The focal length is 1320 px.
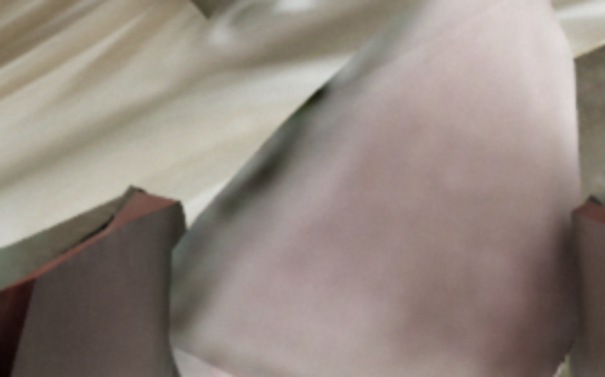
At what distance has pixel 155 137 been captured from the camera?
0.607ft

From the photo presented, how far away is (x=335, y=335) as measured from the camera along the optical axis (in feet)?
0.40

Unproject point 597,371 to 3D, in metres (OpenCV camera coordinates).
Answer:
(0.025, 0.015, 0.112)

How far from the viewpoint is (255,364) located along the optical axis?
0.12 m

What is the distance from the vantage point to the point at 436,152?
0.405ft

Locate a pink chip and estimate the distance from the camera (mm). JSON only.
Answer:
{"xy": [289, 311], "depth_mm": 121}

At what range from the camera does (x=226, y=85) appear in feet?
0.61

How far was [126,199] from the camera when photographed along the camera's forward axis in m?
0.12

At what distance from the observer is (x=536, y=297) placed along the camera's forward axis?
121 mm

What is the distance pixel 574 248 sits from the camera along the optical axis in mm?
121
